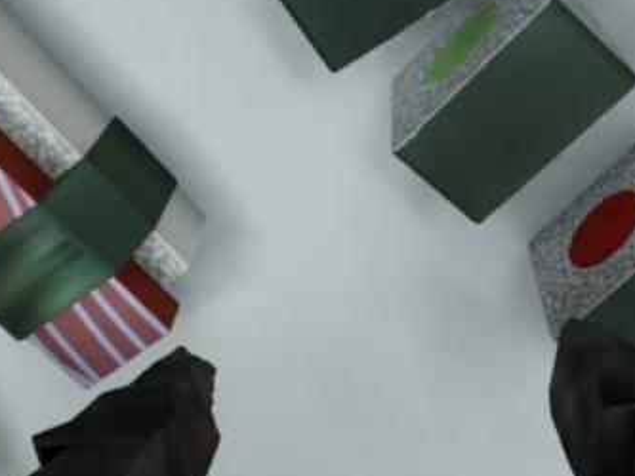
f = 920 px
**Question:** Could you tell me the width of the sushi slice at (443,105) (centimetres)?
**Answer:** About 4.0 cm across.

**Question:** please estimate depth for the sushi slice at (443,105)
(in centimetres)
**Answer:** I'd say 15.0 cm.

